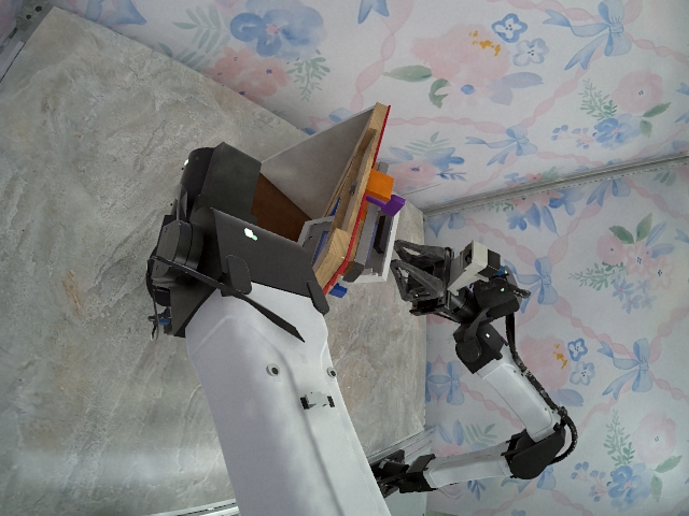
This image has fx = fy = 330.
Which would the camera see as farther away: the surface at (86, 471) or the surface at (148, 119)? surface at (148, 119)
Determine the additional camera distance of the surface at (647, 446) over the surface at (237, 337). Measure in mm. 387
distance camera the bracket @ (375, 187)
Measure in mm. 329
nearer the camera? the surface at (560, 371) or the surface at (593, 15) surface at (593, 15)
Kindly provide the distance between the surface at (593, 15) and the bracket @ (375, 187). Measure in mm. 493
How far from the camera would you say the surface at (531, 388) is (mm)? 463
